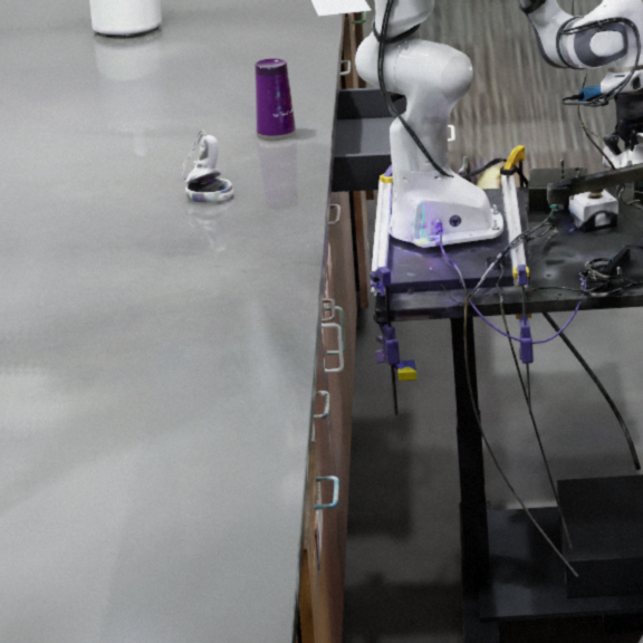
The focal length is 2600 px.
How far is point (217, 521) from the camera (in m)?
3.86
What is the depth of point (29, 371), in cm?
439.2
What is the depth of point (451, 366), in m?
6.60
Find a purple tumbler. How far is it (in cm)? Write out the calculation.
Position in the image: (268, 89)
Endpoints: (274, 58), (276, 140)
Apparent size = sqrt((276 - 274)**2 + (140 - 58)**2) = 82 px
Real size ~ 17.2 cm
Depth = focal length * real size / apparent size = 2600 * 17.2 / 82 = 545.4 cm
